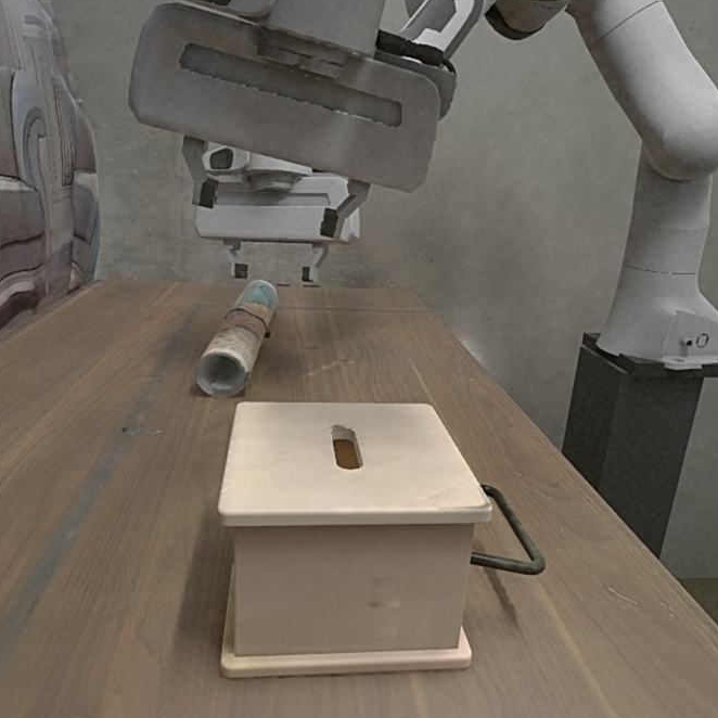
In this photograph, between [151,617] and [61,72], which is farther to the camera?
[61,72]

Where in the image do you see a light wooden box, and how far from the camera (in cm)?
(294, 599), 34.0 cm

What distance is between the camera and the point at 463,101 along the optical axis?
133.7 cm

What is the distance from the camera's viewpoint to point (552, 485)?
0.58 metres

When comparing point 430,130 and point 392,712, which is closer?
point 392,712

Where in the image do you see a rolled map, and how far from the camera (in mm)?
[258,297], 1026 mm

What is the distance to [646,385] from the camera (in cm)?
95.5

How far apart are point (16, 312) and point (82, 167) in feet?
1.13

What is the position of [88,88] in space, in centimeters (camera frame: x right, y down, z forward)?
(-57.8, -57.8, 125.3)

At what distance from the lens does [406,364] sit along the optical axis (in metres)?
0.91

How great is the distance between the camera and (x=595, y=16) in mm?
861

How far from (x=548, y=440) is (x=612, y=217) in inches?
38.60

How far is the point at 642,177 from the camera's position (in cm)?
95.9

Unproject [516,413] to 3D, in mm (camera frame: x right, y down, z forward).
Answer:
(197, 68, 751)

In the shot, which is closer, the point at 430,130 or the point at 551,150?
the point at 430,130

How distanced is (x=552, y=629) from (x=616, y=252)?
1.28 m

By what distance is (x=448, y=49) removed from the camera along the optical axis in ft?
2.25

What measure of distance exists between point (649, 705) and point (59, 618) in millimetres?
361

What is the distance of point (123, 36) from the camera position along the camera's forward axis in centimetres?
122.7
